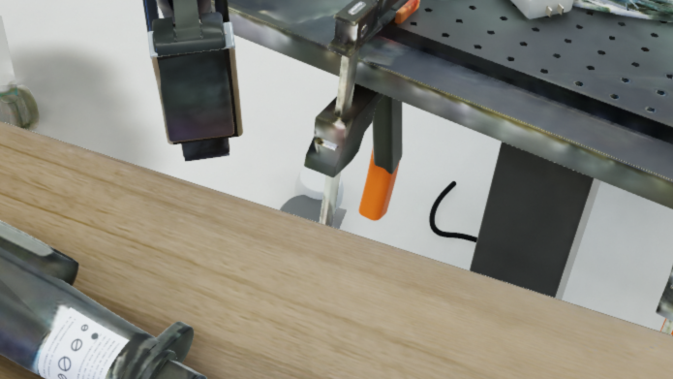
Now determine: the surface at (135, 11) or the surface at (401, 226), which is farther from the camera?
The surface at (135, 11) is more distant.
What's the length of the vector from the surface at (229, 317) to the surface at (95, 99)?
Roughly 140.7 cm.
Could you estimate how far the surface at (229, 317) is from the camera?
About 55.7 cm from the camera.
